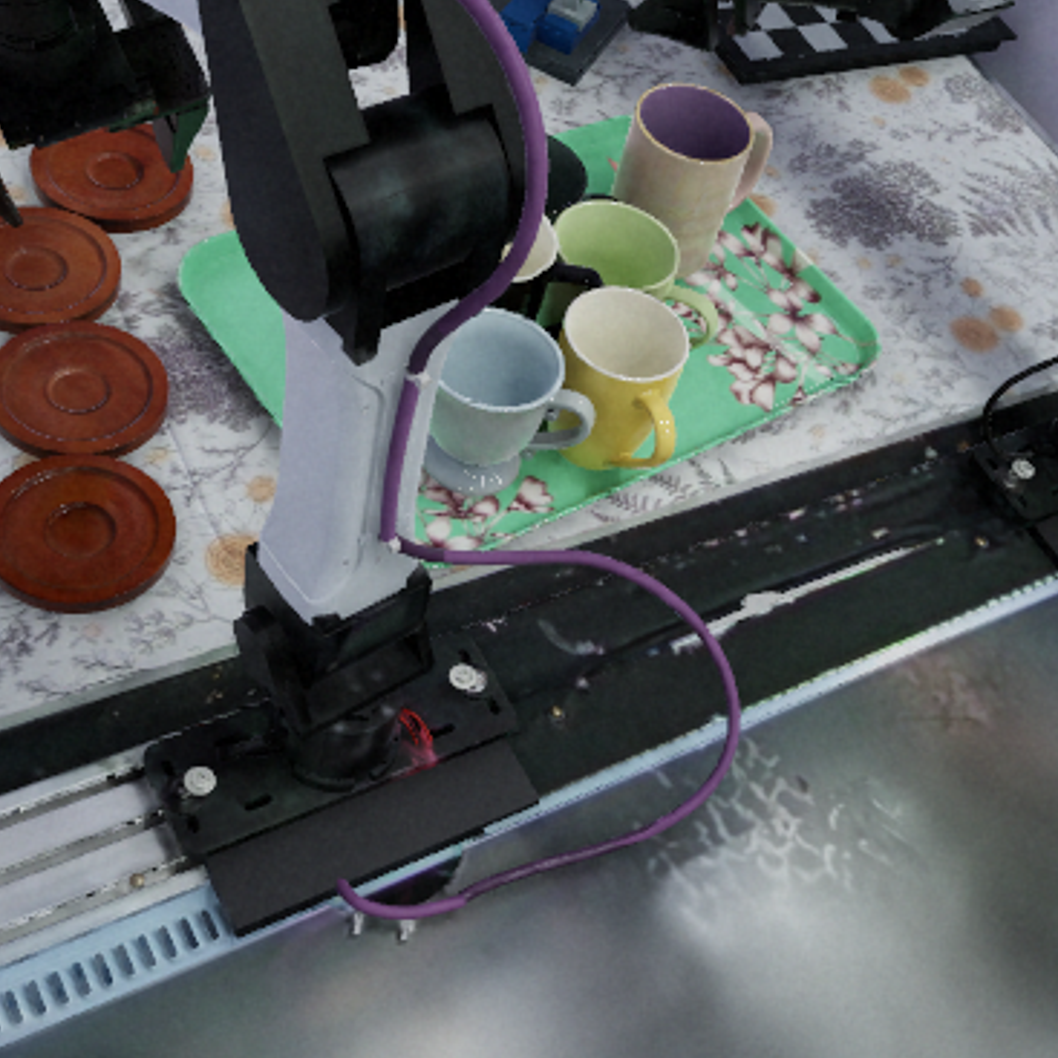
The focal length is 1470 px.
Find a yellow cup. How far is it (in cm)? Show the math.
Pixel: (644, 335)
Opposite edges: (622, 288), (622, 469)
Apparent span = 469 - 288 = 181 px
Real span ≈ 11.6 cm
Depth = focal length * real span / apparent span = 1470 * 11.6 / 181 = 94.2 cm
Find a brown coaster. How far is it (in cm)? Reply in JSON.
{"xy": [10, 292], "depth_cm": 95.3}
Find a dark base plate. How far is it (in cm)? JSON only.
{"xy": [566, 64], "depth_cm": 121.8}
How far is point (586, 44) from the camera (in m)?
1.241
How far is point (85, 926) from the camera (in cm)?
74.2
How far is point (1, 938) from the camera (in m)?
0.735
